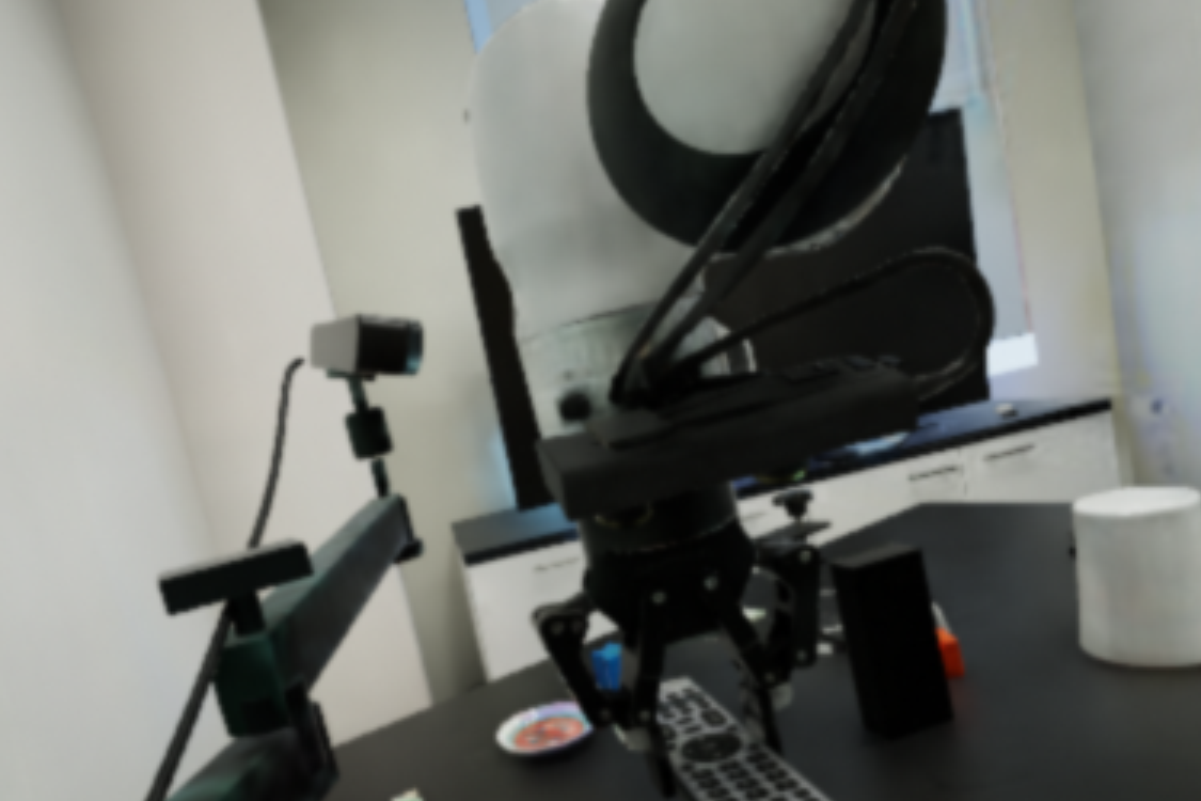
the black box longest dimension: 13.1 cm
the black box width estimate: 6.1 cm
